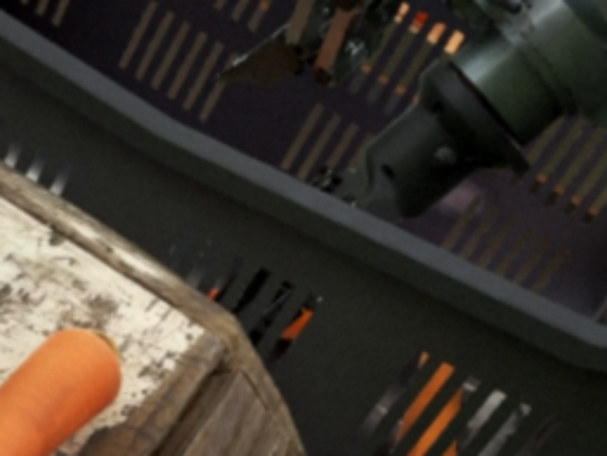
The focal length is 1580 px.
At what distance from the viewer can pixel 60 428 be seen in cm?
55.2

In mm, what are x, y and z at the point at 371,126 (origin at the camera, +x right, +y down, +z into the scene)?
(47, -70, 1093)

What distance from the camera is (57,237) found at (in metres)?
0.672

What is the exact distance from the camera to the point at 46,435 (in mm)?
544

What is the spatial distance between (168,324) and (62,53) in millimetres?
159

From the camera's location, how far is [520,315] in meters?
0.718

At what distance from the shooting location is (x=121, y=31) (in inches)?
44.04

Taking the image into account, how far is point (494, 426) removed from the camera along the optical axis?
75.7cm

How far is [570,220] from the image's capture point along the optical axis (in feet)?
3.545

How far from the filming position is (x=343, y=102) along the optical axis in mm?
1092

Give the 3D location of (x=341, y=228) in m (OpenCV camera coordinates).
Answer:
(0.017, 0.000, 0.726)

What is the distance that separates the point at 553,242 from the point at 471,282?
38.3 centimetres

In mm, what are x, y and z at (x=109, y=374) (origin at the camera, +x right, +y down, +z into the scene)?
(-71, 54, 577)

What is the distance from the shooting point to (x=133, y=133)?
737 millimetres
